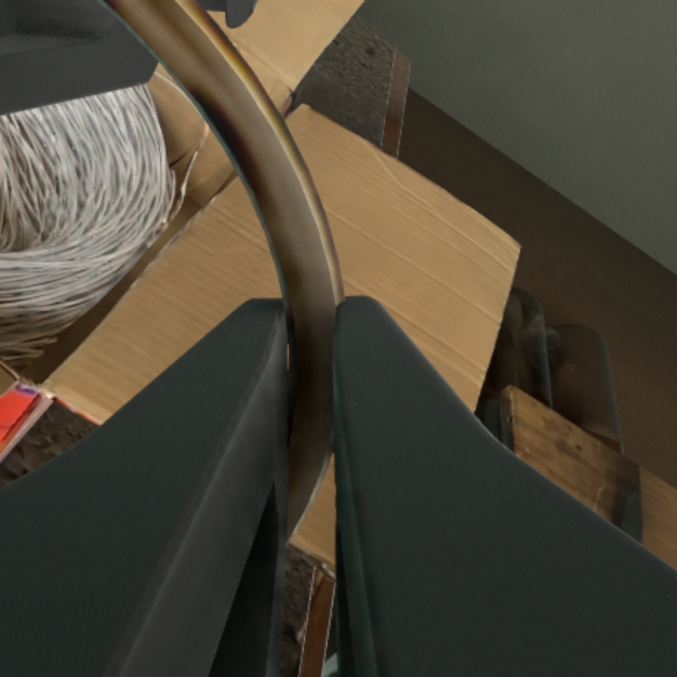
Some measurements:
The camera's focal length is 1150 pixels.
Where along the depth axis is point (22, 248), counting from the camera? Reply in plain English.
About 494 mm from the camera.
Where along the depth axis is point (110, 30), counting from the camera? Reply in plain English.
About 194 mm from the camera.
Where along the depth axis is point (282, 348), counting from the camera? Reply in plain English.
About 84 mm from the camera.
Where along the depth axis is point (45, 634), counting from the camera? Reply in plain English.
About 38 mm from the camera.
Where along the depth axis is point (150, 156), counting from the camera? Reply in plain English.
About 588 mm from the camera.
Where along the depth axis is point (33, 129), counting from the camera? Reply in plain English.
About 593 mm from the camera.
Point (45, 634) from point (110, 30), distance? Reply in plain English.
I get 170 mm.
